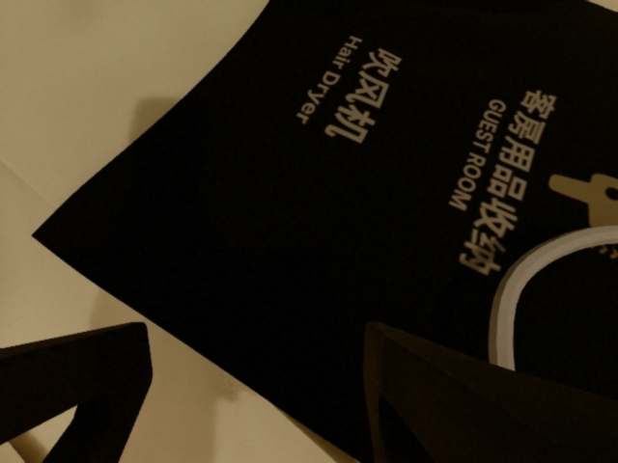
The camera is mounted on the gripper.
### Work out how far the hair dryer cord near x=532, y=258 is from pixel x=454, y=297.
Approximately 2.8 cm.

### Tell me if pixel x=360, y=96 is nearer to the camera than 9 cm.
No.

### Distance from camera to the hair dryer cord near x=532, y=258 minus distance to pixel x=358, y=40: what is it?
Approximately -7.4 cm.

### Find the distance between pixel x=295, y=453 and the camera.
Approximately 17.0 cm.

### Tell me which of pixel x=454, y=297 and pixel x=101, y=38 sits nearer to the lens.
Pixel x=454, y=297.

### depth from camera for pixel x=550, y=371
Approximately 10.3 cm.

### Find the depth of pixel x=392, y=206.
Approximately 13.0 cm.

